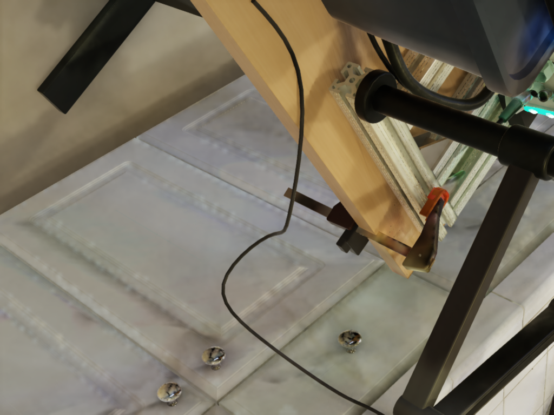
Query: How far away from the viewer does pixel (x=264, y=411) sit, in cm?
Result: 107.3 cm
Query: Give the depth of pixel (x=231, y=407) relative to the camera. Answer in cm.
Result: 109.0 cm
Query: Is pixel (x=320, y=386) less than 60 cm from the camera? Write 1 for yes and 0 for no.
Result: 0
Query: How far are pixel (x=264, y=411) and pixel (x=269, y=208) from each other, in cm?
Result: 41.5 cm
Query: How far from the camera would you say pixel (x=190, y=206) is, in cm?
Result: 144.4 cm
